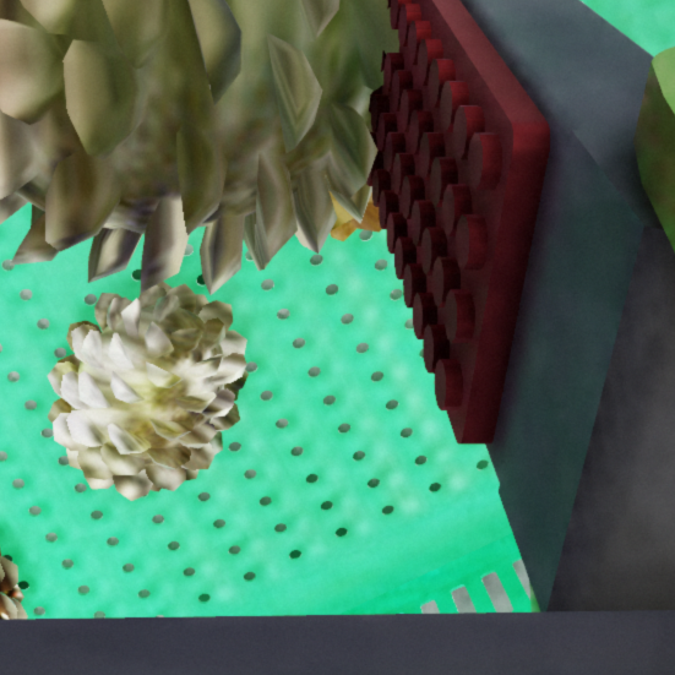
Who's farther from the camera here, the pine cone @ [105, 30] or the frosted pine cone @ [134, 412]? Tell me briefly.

Probably the frosted pine cone.

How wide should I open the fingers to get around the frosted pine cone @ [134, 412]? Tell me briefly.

It's about 39 mm across.

